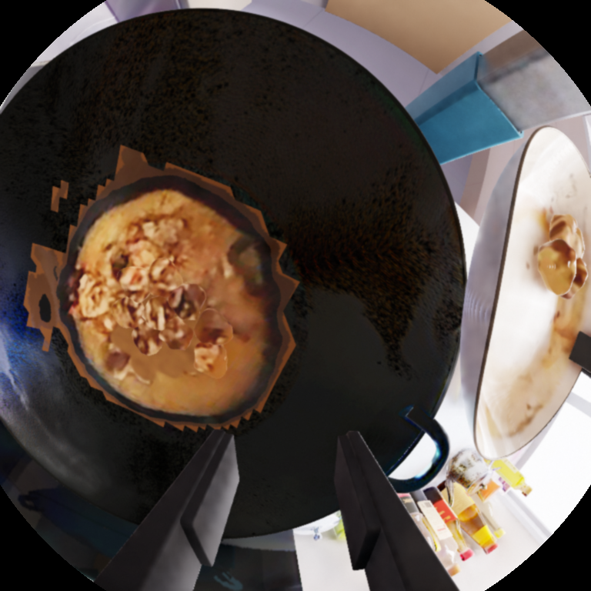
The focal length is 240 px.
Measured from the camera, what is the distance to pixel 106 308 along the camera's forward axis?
0.168m

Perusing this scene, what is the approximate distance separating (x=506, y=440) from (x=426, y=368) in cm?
7.8

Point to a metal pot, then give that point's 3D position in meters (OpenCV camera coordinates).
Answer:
[469,461], at (0.406, 0.388, 0.366)

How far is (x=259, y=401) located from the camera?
19.6 centimetres

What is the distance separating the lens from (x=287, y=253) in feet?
0.547

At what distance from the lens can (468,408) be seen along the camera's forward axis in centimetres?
7.0

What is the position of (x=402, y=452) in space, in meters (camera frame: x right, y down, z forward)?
(0.077, 0.112, 0.137)

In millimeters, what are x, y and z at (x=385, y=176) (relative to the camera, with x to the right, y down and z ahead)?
(47, -63, 112)

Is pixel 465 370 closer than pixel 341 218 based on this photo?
Yes

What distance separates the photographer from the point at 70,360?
0.518ft

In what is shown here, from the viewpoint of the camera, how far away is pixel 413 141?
0.091 metres

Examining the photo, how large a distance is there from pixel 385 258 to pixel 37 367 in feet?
1.049

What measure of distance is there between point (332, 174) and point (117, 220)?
0.167 m

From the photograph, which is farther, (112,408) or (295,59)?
(112,408)

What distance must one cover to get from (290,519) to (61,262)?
305 mm

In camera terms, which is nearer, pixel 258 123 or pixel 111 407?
pixel 258 123

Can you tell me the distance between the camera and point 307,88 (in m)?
0.093

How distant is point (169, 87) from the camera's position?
94 mm
